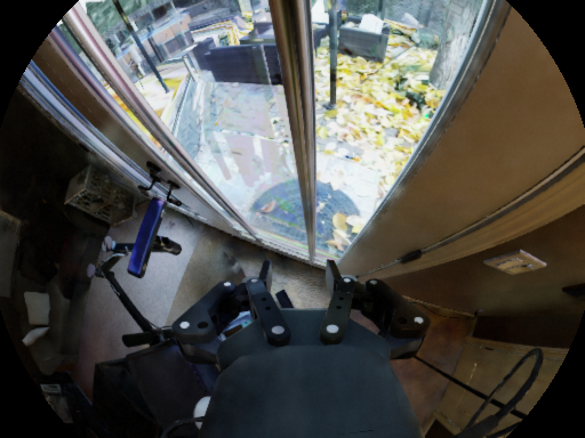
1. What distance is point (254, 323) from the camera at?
3.9 in
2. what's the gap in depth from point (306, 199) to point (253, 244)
45.7 in
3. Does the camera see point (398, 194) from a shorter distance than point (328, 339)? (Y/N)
N
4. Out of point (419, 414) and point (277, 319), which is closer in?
point (277, 319)
